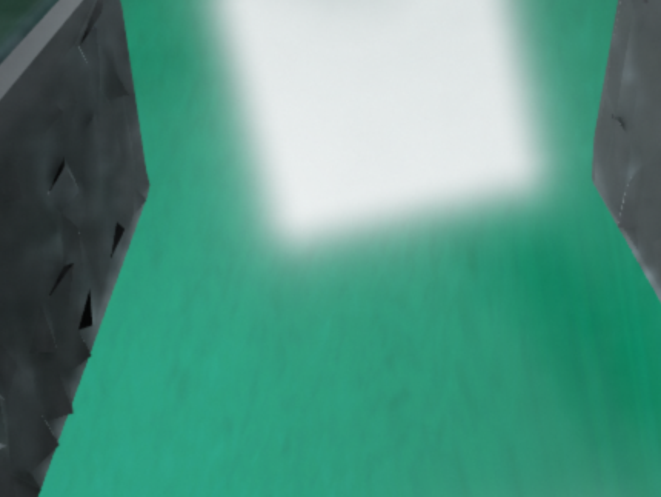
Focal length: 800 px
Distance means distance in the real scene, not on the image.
Distance, pixel column 498, row 246 to pixel column 120, row 246?
Answer: About 11.0 centimeters.
How far is pixel column 380, row 106 from me, looking through this camera?
Answer: About 15.6 centimeters.
how far is pixel column 380, row 106 from pixel column 529, row 410 in real life
Answer: About 7.6 centimeters.
What's the distance from my viewpoint to pixel column 498, row 246?
Answer: About 16.7 centimeters.
What's the range from the camera to pixel column 120, row 246?
Answer: About 7.1 centimeters.
